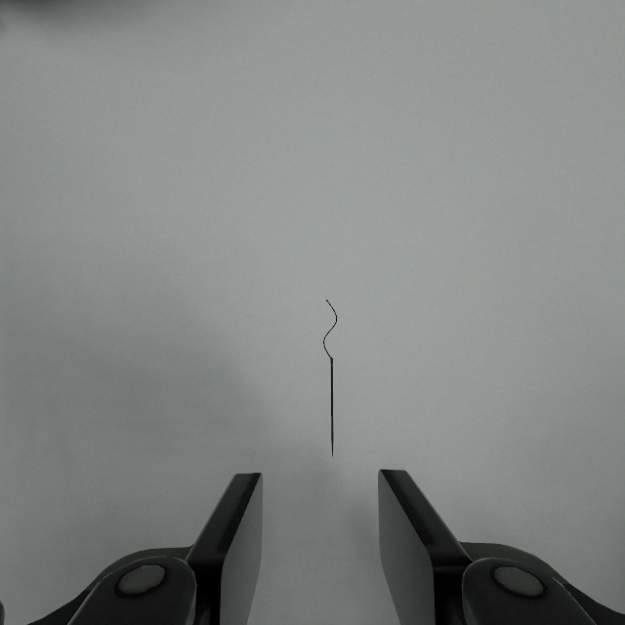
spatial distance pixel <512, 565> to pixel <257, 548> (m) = 0.05
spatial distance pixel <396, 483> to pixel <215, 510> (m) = 0.04
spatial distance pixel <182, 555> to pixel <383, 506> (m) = 0.04
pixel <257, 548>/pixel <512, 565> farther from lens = pixel <257, 548>
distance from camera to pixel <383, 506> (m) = 0.08
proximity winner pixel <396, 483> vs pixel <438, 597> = pixel <438, 597>
